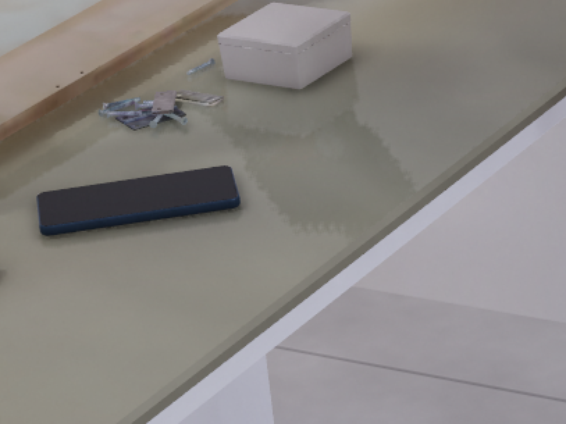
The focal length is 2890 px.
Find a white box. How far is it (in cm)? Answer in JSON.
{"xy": [253, 45], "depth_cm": 252.4}
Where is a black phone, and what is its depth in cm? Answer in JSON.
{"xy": [128, 193], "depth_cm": 231.0}
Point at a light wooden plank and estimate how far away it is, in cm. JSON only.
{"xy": [95, 35], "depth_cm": 258.5}
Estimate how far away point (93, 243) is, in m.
2.25
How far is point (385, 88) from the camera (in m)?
2.50
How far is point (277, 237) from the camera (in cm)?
222.5
